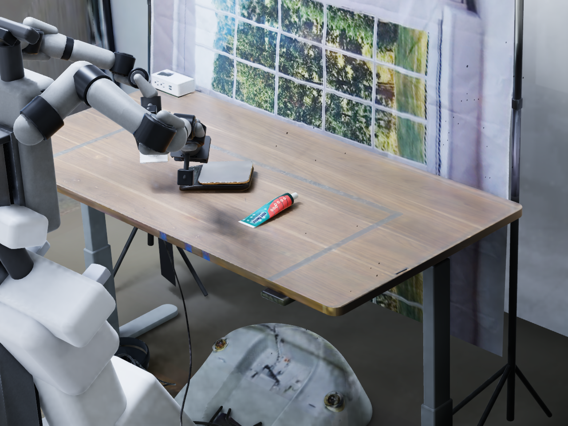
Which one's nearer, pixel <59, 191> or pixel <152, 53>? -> Pixel <59, 191> is closer to the camera.
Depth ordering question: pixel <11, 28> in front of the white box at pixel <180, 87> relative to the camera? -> Yes.
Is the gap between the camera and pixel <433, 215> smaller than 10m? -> Yes.
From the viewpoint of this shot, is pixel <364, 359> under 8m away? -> Yes.
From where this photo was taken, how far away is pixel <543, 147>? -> It's roughly 5.08m from the lens.
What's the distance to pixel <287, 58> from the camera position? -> Roughly 4.75m from the viewpoint.
